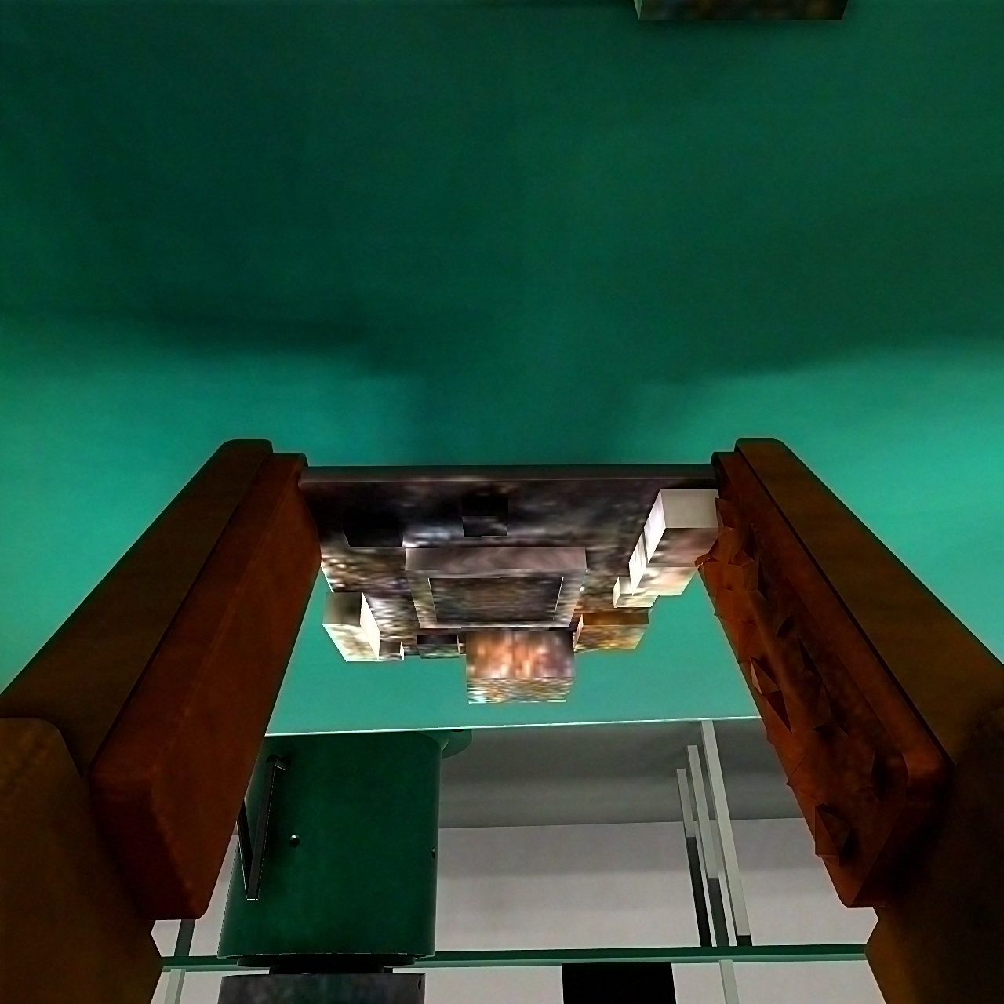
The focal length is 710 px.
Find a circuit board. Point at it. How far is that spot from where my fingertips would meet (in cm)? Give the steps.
Where the fingertips would meet: at (504, 506), depth ≈ 6.7 cm
Circuit board: at (574, 529), depth ≈ 6.8 cm
Forward = object depth − fingertip depth = 6.8 − 6.7 = 0.1 cm
Right of the fingertips ≈ 0.7 cm
Down from the fingertips ≈ 0.2 cm
Distance = √(forward² + right² + down²) = √(0.1² + 0.7² + 0.2²) = 0.7 cm
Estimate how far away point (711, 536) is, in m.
0.062
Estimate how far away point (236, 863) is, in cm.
33.9
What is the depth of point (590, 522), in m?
0.067
